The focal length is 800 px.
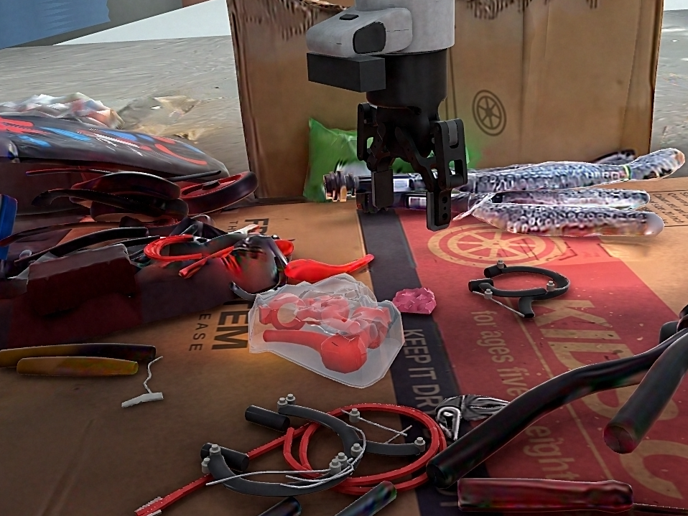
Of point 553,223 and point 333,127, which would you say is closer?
point 553,223

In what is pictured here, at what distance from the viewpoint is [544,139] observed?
4.054ft

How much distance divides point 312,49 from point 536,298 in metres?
0.339

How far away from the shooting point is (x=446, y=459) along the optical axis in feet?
1.771

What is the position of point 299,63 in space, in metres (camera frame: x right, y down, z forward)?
(-0.065, -0.288, 1.185)

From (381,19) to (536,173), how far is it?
49.6cm

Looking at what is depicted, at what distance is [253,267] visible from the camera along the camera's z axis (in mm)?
896

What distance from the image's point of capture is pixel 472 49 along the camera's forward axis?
46.77 inches

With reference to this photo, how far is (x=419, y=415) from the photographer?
0.615m

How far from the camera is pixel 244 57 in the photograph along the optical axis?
1184 mm

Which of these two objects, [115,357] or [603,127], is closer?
[115,357]

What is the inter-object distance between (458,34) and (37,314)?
72.1 centimetres

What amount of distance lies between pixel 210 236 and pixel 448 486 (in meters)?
0.508

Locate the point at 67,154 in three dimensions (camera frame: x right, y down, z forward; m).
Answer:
(-0.352, -0.132, 1.024)

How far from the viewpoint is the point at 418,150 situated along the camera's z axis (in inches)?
28.70

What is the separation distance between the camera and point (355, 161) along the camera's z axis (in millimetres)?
1181

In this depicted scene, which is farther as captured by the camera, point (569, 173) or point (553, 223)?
point (569, 173)
